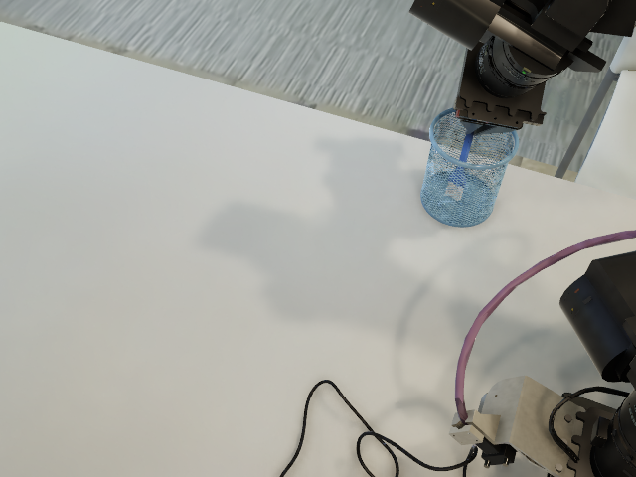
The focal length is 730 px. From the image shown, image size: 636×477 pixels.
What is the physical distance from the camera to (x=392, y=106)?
2.500 m

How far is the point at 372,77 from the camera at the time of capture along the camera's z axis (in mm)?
2598

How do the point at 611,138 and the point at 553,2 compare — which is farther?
the point at 611,138

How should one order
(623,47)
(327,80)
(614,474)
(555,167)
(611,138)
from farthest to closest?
(327,80) → (555,167) → (623,47) → (611,138) → (614,474)

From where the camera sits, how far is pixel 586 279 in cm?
48.7

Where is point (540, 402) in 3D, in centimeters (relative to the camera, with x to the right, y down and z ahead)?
(16.1, 11.9, 53.2)

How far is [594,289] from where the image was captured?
48.1cm

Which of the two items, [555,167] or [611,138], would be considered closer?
[611,138]

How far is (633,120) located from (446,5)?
993 mm

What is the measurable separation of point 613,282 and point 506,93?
232mm

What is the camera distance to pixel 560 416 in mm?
533

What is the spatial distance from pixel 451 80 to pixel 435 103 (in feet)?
0.471

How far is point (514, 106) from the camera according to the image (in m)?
0.655

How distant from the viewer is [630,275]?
463mm

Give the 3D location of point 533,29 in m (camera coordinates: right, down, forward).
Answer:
(0.159, -0.154, 0.542)

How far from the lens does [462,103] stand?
65.9 centimetres

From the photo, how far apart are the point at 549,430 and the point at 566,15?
0.930 ft
